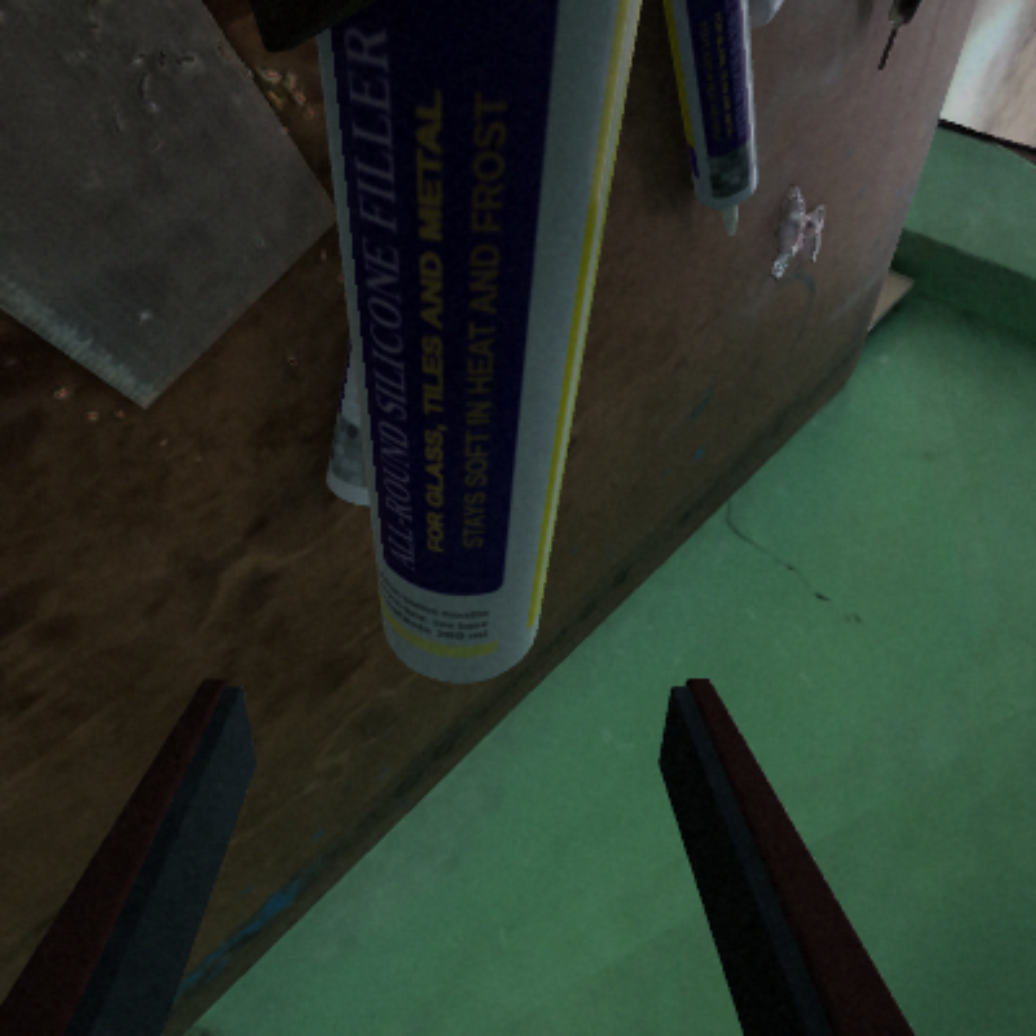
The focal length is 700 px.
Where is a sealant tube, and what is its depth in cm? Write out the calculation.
Pixel: (703, 89)
Edges: (681, 105), (753, 100)
Size in the image = √((753 − 681)² + (105 − 100)²) = 72 px
Actual size ≈ 4.7 cm
Distance from the camera = focal length × actual size ÷ size in the image = 700 × 4.7 ÷ 72 = 45.7 cm
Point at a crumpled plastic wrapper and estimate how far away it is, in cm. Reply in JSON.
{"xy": [796, 226], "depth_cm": 67.7}
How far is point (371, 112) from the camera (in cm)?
9.7
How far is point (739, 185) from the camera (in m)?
0.532
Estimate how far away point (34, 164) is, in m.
0.269
